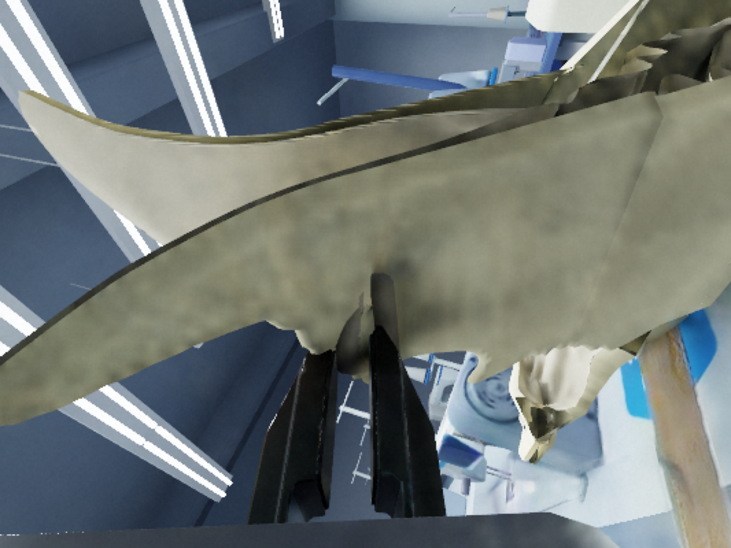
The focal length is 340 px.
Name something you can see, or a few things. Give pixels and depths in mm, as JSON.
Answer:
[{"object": "cream cloth garment", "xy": [609, 189], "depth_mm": 116}]

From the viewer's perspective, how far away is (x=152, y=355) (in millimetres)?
60

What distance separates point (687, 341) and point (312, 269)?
1.615 feet

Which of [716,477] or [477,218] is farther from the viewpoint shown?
[716,477]

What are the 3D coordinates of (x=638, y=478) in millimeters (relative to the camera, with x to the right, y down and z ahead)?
(337, 253, 413)

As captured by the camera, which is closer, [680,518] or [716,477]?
[716,477]

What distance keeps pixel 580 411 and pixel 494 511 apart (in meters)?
1.006

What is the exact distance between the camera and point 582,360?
248mm

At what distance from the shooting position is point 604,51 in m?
0.193

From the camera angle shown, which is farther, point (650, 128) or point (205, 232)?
point (650, 128)

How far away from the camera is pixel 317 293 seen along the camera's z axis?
9.2 centimetres

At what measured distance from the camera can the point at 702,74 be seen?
17.4 centimetres

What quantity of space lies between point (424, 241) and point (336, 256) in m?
0.028

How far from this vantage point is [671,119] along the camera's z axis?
0.104 meters

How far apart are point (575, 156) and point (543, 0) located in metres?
0.951

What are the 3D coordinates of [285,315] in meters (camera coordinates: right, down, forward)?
(-0.020, 0.011, 0.087)

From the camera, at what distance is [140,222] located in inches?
5.56

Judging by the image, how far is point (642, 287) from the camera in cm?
16.6
